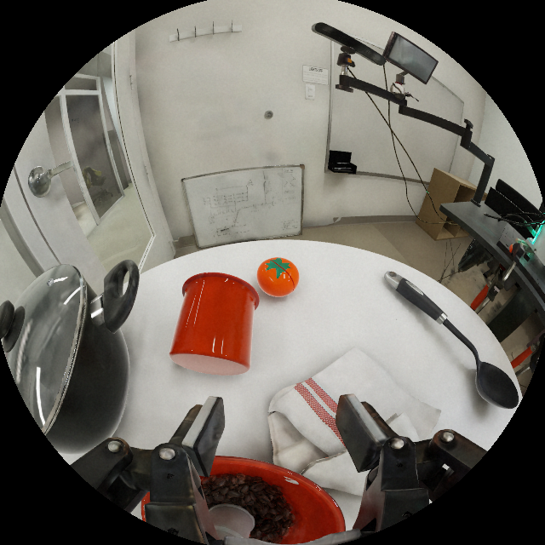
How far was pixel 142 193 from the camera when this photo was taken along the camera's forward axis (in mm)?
923

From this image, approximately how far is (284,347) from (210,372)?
0.298 feet

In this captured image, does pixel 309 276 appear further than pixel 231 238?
No

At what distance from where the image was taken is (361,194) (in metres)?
1.550

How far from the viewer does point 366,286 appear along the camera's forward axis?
0.283 meters

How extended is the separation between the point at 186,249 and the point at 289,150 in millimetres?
1144

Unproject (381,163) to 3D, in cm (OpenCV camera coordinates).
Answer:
(97.5, -96.7, 133.8)

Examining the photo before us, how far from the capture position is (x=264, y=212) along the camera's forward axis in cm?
146.1

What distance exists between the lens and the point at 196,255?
34.1cm

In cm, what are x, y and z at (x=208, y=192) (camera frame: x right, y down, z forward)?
(-46.7, -58.4, 126.6)

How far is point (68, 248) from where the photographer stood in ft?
1.188

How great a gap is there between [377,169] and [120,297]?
1.894m

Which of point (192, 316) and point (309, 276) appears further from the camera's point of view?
point (309, 276)

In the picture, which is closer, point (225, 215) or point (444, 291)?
point (444, 291)

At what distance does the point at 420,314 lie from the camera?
9.36 inches

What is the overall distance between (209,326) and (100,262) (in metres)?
0.734

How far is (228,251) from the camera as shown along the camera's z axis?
34.7 cm
